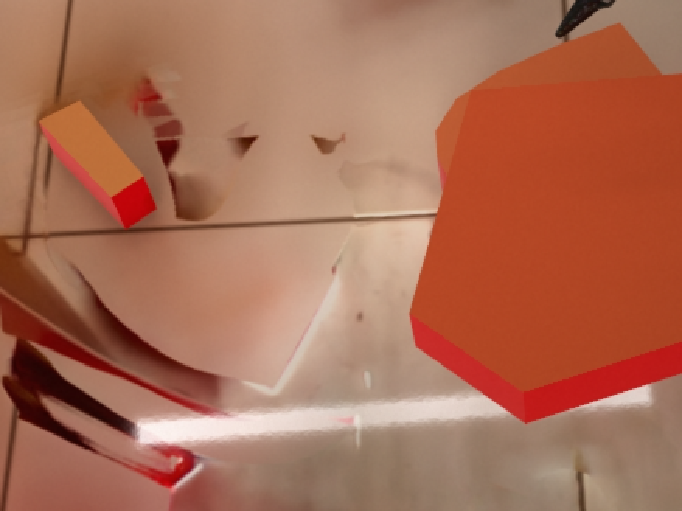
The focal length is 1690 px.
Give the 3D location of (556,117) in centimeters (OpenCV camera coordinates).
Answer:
(14.6, -9.3, 113.6)

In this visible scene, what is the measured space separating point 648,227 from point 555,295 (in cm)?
7.8

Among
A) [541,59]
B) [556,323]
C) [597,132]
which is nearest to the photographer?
[556,323]

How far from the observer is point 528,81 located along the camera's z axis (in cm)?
126.8

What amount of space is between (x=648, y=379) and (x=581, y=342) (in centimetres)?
5.8

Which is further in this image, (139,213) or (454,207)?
(139,213)

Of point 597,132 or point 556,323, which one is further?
point 597,132

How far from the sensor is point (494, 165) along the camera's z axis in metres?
1.123

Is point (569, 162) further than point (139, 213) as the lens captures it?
No

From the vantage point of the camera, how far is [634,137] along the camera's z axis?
1.120 metres

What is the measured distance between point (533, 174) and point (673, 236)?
10.2cm

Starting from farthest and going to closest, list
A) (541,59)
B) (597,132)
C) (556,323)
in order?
(541,59)
(597,132)
(556,323)

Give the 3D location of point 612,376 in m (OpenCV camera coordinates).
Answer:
(0.170, 0.076, 1.055)

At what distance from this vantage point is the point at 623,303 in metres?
1.059

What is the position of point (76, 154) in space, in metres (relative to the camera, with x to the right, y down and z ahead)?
(-0.200, -0.076, 1.286)

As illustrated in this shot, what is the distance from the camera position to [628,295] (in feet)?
3.483

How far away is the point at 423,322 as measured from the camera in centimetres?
107.1

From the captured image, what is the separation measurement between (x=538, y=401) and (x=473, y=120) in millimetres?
206

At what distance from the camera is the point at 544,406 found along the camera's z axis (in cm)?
106.3

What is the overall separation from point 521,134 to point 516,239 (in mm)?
82

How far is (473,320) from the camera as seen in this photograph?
42.01 inches

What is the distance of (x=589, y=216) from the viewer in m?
1.094

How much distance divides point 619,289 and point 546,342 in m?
0.059
